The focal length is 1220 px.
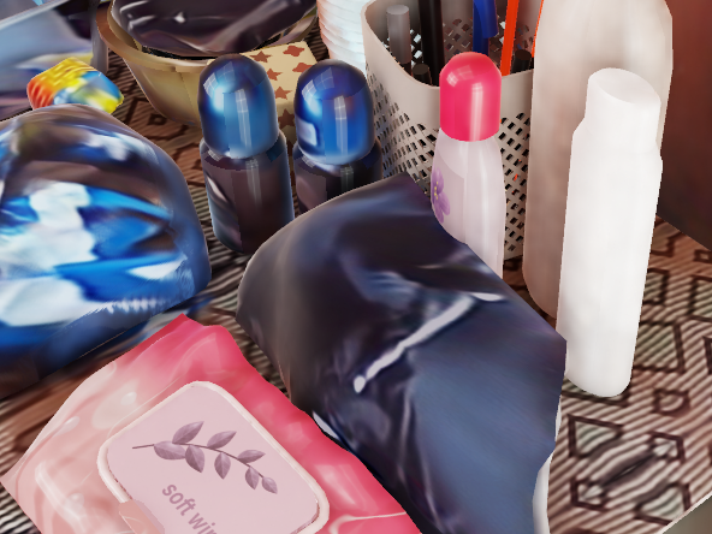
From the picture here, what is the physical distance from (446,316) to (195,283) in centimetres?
16.8

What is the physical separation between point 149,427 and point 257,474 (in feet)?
0.174

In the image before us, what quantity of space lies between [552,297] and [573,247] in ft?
0.243

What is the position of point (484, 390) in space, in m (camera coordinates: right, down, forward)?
(0.051, 0.049, 0.480)

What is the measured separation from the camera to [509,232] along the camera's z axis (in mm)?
621

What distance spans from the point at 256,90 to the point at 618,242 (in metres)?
0.196

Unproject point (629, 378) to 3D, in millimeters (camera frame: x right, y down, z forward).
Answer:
(127, 52, 557)

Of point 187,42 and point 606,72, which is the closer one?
point 606,72

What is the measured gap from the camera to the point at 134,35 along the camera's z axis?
0.692 meters

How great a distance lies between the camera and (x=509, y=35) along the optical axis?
63.1cm

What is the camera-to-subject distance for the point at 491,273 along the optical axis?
525 mm

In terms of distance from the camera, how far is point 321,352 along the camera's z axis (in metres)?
0.521

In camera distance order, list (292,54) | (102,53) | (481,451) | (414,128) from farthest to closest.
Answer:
(102,53)
(292,54)
(414,128)
(481,451)

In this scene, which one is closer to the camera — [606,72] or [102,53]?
[606,72]

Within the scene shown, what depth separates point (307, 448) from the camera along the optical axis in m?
0.498

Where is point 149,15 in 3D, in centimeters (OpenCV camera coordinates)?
(-11.2, -13.7, 69.1)

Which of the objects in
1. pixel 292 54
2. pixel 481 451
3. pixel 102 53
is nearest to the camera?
pixel 481 451

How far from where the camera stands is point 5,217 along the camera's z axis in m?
0.585

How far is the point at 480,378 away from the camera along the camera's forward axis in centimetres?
48.3

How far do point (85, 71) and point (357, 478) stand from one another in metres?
0.340

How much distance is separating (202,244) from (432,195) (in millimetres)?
129

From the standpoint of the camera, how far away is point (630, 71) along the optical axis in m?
0.494

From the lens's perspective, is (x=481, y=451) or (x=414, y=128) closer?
(x=481, y=451)
